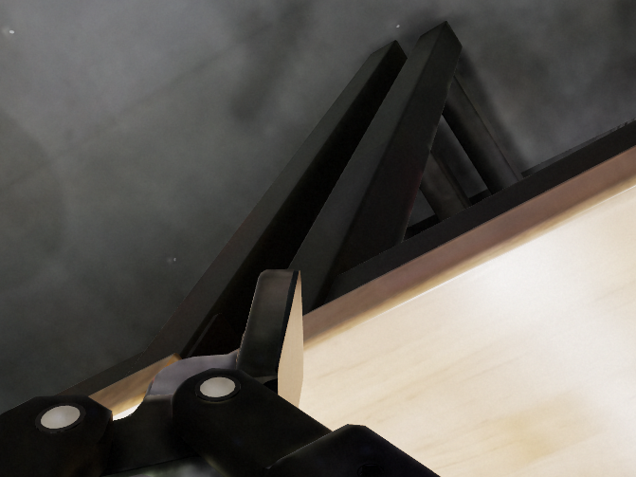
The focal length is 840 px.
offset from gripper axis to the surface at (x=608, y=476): Right by 0.082 m, down by 0.179 m
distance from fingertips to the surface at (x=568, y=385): 0.227 m
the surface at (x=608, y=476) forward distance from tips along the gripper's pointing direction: 0.173 m
